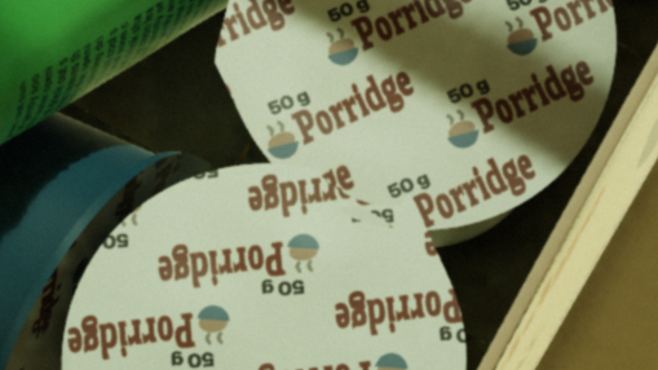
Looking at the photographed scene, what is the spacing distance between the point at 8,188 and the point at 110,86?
9.8 cm

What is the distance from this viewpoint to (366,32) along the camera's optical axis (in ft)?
1.820

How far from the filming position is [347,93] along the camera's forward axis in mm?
552

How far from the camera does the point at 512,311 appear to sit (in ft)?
1.149

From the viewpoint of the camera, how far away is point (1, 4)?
0.527m

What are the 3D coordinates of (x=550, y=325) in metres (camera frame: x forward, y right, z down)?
(0.578, 0.056, 0.035)

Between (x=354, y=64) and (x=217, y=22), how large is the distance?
11.1cm

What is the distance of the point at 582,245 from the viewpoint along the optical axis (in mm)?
519

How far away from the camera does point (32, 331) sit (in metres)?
0.552

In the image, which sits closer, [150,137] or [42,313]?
[42,313]

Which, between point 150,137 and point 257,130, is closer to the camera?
point 257,130

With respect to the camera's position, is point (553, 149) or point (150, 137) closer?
point (553, 149)

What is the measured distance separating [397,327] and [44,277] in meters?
0.084

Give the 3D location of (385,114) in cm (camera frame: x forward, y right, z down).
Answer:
(55.1, 1.4, -1.7)

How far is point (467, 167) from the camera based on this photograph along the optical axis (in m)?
0.547

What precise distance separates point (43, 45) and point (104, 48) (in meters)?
0.024

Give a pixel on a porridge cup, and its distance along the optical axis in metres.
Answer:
(343, 73), 0.553 metres

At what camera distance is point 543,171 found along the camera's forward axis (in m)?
0.546
